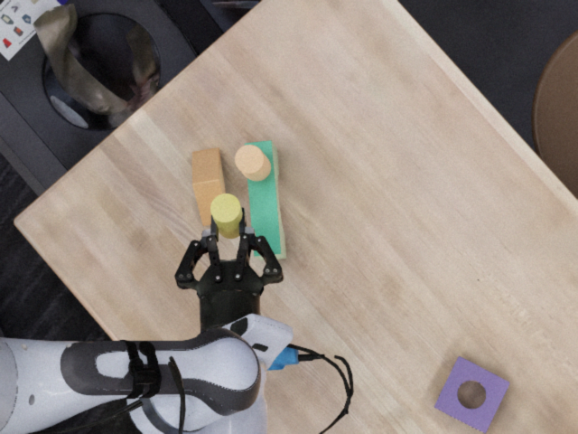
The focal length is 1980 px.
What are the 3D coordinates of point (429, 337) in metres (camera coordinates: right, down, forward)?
(0.188, 0.161, 2.657)

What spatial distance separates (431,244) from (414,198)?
66 millimetres

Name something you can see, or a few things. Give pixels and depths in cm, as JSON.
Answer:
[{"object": "orange triangular block", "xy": [210, 182], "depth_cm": 265.8}, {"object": "yellow cylinder", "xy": [229, 209], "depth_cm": 249.4}, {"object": "purple block", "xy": [442, 403], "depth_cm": 260.8}, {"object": "orange cylinder", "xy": [251, 154], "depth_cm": 255.3}]

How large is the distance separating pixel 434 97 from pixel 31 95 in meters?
0.82

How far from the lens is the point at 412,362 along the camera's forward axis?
8.714 feet

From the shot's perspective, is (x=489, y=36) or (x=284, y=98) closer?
(x=284, y=98)

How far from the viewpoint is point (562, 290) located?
2.65 meters

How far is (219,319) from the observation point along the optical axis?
7.969 ft

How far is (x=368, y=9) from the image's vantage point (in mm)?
2712

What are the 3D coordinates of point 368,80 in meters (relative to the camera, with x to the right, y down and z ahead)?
(0.109, -0.186, 2.702)

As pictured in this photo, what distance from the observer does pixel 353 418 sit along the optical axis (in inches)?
104.58

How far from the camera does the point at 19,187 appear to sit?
147.35 inches

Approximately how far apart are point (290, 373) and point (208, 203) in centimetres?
25.4

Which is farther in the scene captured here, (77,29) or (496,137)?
(77,29)

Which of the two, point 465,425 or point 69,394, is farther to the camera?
point 465,425

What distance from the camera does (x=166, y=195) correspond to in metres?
2.71

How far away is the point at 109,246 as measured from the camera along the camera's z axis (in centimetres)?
271.5

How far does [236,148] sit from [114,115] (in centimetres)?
76.0
